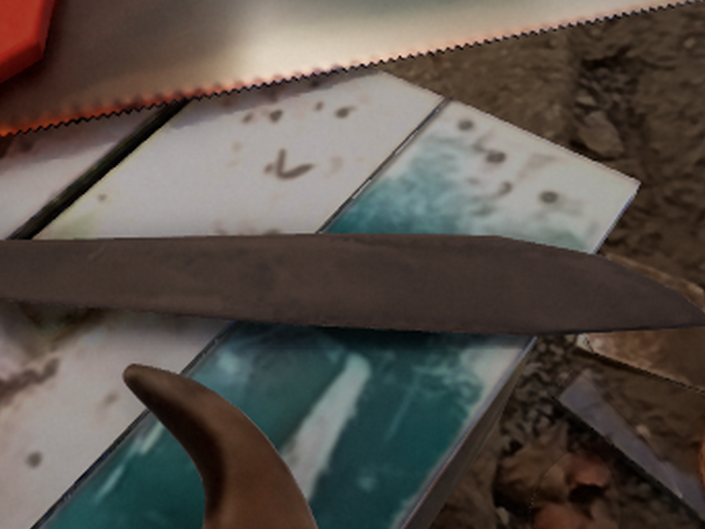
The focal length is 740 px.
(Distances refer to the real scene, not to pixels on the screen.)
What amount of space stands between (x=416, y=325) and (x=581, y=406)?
0.435 m

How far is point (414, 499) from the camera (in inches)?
7.97

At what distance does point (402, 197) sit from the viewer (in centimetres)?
26.8

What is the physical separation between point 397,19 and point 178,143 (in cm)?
10.8

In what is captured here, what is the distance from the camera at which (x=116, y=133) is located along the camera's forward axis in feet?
0.930

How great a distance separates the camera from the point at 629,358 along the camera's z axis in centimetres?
65.1

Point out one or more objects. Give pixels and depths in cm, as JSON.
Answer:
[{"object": "hand saw", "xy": [73, 34], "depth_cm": 30.3}, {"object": "small grey scrap", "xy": [600, 410], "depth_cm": 62.4}, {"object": "machete", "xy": [416, 290], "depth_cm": 23.5}]

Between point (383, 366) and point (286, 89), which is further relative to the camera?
point (286, 89)

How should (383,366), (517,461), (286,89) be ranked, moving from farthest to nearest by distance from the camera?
(517,461) → (286,89) → (383,366)

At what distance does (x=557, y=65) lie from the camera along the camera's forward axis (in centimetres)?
78.5

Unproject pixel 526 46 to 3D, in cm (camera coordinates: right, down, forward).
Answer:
(16.7, -21.5, 79.0)

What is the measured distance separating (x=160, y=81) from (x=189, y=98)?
0.016m

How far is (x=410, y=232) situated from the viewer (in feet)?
0.847

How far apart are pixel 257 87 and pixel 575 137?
1.717 feet

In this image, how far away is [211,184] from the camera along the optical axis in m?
0.269

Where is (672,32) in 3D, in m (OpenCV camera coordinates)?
(0.317, -0.233, 0.830)

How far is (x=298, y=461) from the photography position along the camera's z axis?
208 millimetres

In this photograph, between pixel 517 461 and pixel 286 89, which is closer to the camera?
pixel 286 89
